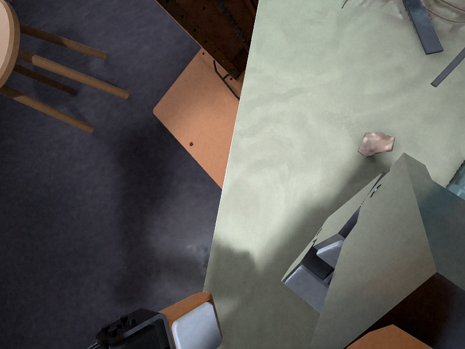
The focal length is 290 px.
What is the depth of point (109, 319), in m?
1.22
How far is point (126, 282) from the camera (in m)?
1.20
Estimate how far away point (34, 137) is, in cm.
146.5
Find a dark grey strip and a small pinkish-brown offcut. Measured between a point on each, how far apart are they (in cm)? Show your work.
Dark grey strip: pixel (420, 19), depth: about 18.9 cm
Small pinkish-brown offcut: pixel (375, 146), depth: about 19.4 cm
Difference across the image: about 8.6 cm
Depth difference = 19.4 - 18.9 = 0.5 cm
Straight-line distance = sqrt(difference across the image^2 + depth difference^2) = sqrt(8.6^2 + 0.5^2) = 8.6 cm
